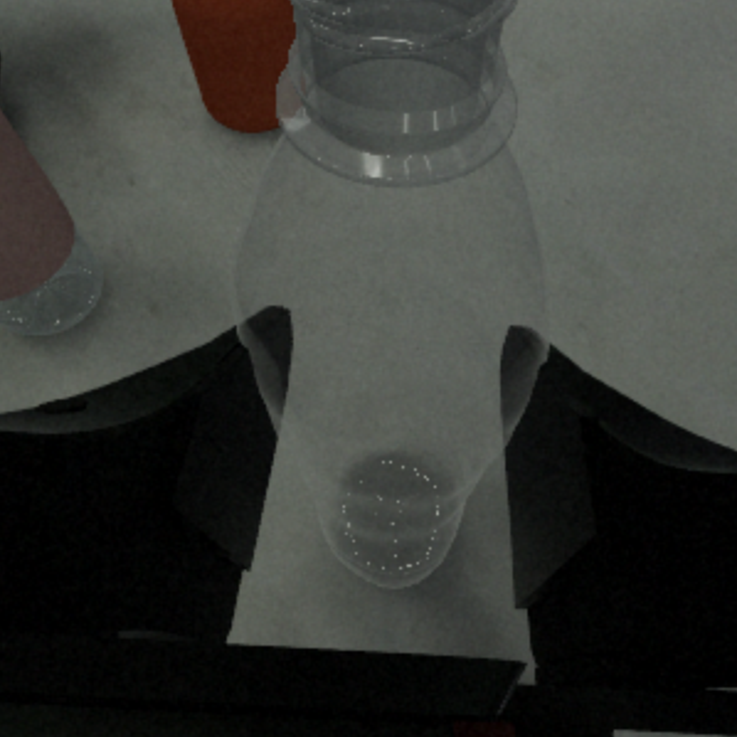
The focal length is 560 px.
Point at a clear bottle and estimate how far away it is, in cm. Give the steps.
Pixel: (435, 346)
Endpoints: (232, 256), (544, 256)
Size in pixels = 544 - 232 = 312 px
Actual size ~ 5.1 cm
Distance from the camera = focal length * actual size / size in pixels = 560 * 5.1 / 312 = 9.2 cm
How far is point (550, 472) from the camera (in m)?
0.095
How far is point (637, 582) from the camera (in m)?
0.069
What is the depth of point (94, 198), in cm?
32.1
